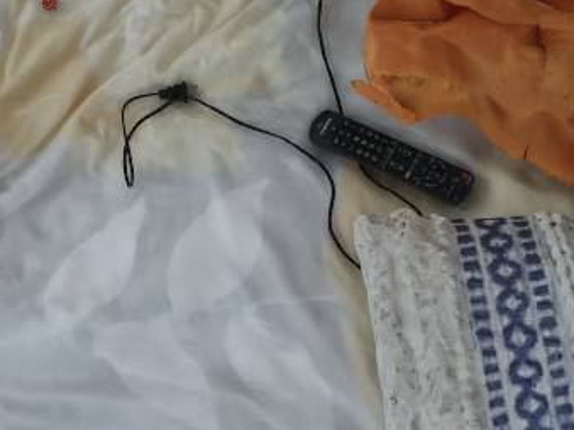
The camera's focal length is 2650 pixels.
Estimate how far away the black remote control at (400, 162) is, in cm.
329.7
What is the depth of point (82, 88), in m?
3.296
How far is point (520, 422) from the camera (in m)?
2.973
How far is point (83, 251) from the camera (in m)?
3.222
